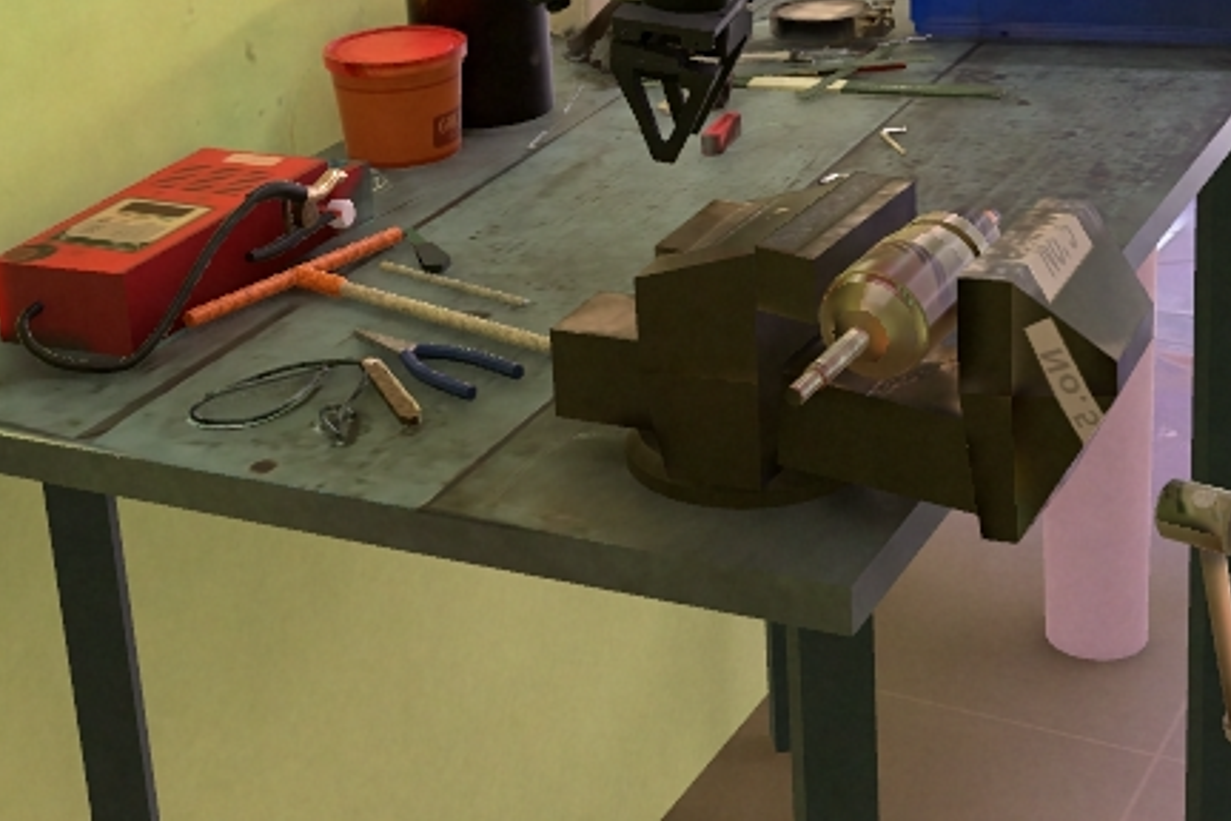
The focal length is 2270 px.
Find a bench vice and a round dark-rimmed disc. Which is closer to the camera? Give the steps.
Bench vice: pixel (722, 346), depth ≈ 117.5 cm
Round dark-rimmed disc: pixel (839, 29), depth ≈ 205.5 cm
Depths: 117.5 < 205.5
Closer: bench vice
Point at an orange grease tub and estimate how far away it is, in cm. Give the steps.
Position in the image: (369, 115)
Endpoints: (339, 122), (461, 111)
Size in the image = √((461 - 339)² + (122 - 111)²) = 122 px
True size ≈ 10.0 cm
Distance from the camera = focal length · true size / size in the image = 2270 · 10.0 / 122 = 186.1 cm
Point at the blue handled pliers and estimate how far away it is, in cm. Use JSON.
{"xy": [454, 354], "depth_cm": 144.7}
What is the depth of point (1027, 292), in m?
1.078
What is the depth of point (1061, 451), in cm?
110.5
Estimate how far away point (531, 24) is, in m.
1.919
